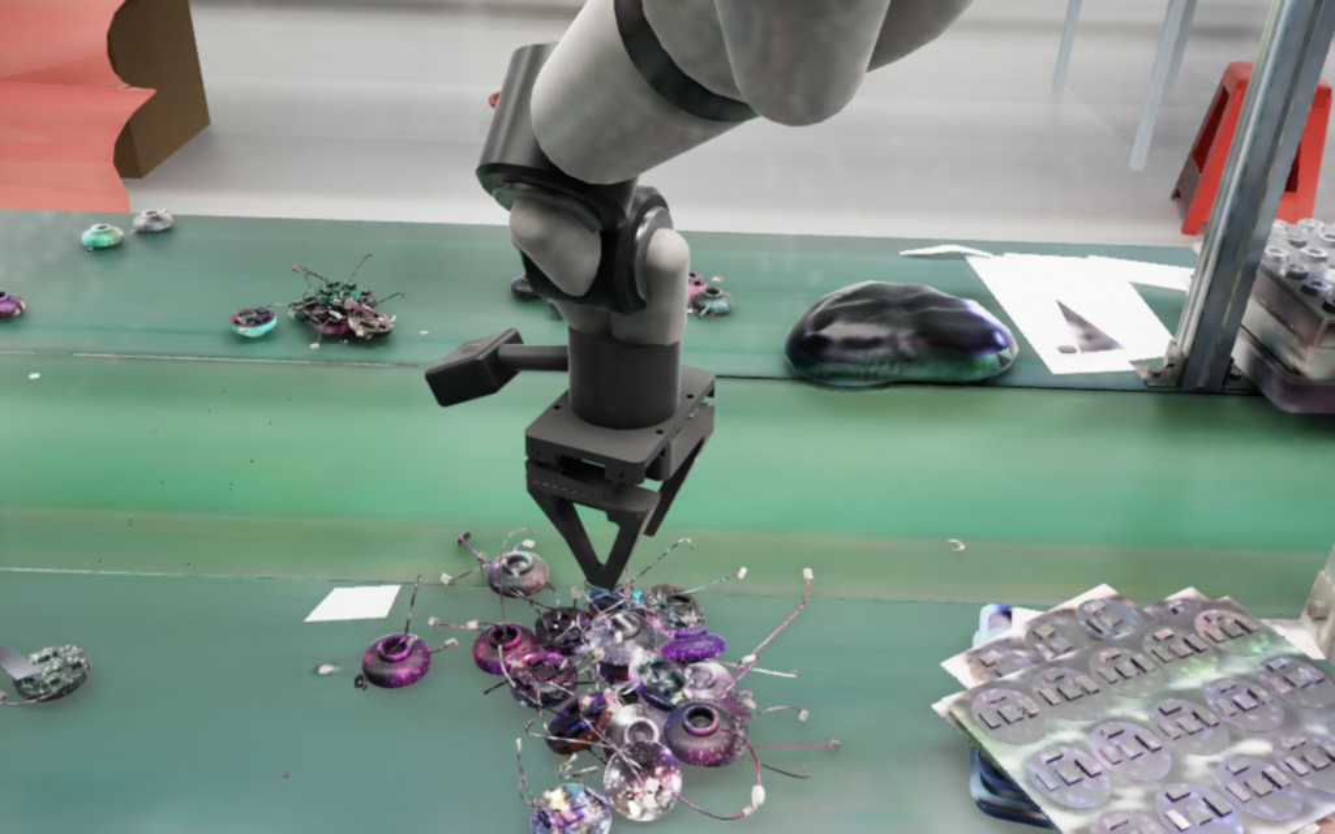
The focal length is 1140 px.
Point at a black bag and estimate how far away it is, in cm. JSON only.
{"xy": [848, 330], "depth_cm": 104.7}
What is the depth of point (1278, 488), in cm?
91.5
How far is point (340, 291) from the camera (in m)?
1.10
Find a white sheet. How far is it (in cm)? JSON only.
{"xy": [1100, 319], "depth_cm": 117.0}
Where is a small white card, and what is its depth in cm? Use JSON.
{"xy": [339, 605], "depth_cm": 75.9}
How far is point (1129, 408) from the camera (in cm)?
101.9
